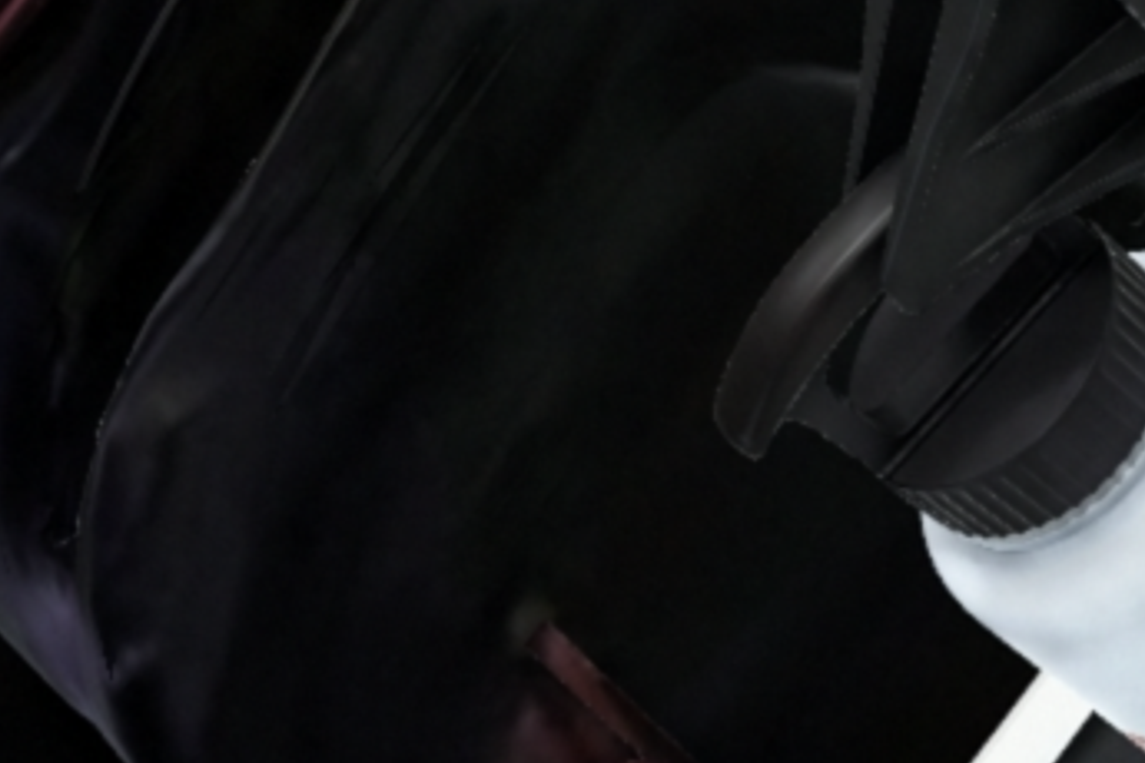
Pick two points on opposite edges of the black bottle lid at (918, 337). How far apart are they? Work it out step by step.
Real size ≈ 8.2 cm
Edges: (776, 279), (1144, 430)
Apparent size = √((1144 − 776)² + (430 − 279)²) = 398 px
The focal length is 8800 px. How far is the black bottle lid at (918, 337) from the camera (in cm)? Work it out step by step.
Depth = focal length × real size ÷ apparent size = 8800 × 8.2 ÷ 398 = 181.3 cm
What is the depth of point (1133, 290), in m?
1.808
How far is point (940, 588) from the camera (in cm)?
216.2
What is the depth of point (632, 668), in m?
2.123
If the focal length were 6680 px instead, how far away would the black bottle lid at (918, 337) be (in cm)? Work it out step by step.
Depth = focal length × real size ÷ apparent size = 6680 × 8.2 ÷ 398 = 137.6 cm
